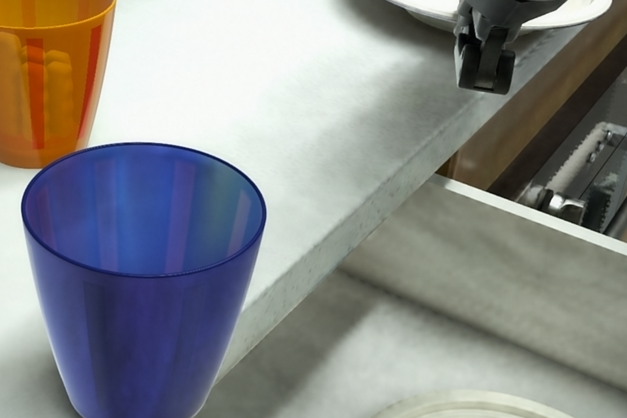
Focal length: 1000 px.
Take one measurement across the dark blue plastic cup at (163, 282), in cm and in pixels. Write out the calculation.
Physical size ≈ 6.9 cm
Edges: (39, 306), (254, 265)
Size in pixels = √((254 - 39)² + (306 - 265)²) = 219 px
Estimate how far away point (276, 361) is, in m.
0.618
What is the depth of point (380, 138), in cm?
53.6
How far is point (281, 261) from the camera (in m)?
0.434
